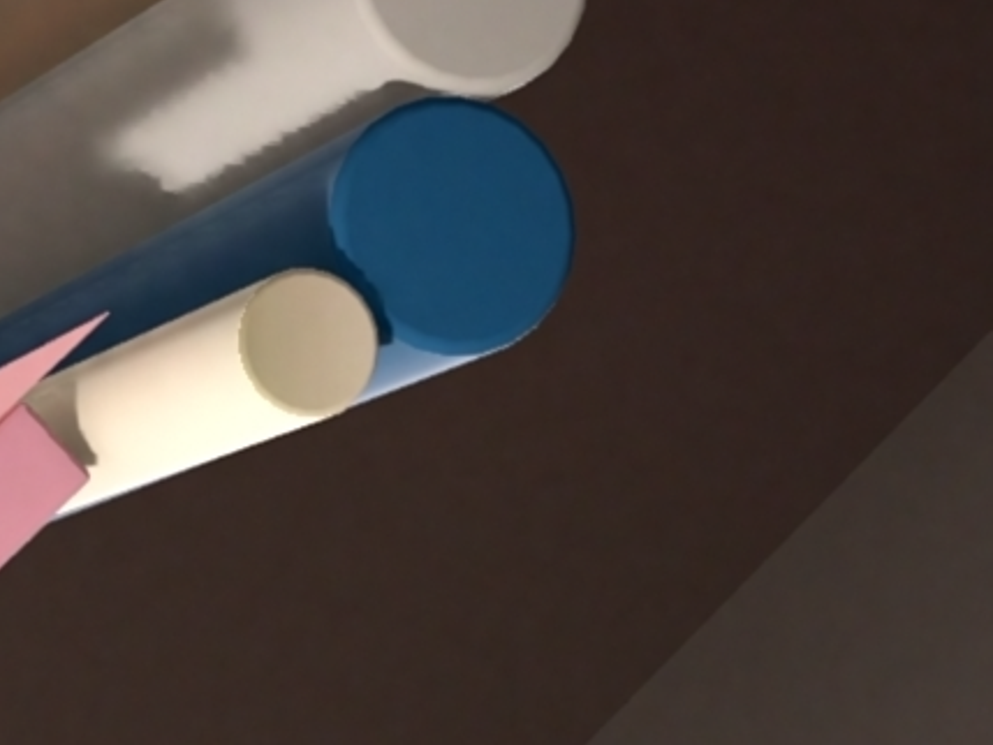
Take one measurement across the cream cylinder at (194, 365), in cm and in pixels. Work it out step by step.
Real span ≈ 3.4 cm
Endpoints: (174, 319), (231, 450)
Span in pixels = √((231 - 174)² + (450 - 319)²) = 143 px
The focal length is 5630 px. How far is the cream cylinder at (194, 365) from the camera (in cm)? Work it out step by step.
Depth = focal length · real span / span in pixels = 5630 · 3.4 / 143 = 133.9 cm
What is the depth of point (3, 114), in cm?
155.4
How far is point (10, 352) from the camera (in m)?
1.54
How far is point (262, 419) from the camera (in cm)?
127.7
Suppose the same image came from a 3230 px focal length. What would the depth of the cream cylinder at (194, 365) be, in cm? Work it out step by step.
Depth = focal length · real span / span in pixels = 3230 · 3.4 / 143 = 76.8 cm
